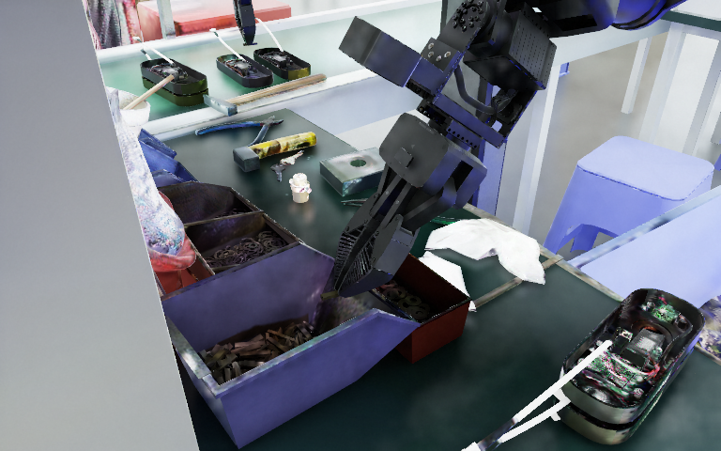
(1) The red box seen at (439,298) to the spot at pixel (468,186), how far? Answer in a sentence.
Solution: I get 16.8 centimeters.
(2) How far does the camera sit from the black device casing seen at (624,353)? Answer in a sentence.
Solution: It's about 54.1 centimeters away.
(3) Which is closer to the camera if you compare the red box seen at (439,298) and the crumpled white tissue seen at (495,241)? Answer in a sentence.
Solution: The red box is closer to the camera.
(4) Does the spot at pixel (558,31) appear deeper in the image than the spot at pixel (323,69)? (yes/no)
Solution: No
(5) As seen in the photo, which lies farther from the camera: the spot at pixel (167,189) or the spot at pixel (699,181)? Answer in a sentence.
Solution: The spot at pixel (699,181) is the more distant one.
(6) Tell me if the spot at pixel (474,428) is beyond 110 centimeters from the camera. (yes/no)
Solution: No
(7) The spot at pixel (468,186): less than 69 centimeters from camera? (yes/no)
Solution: Yes
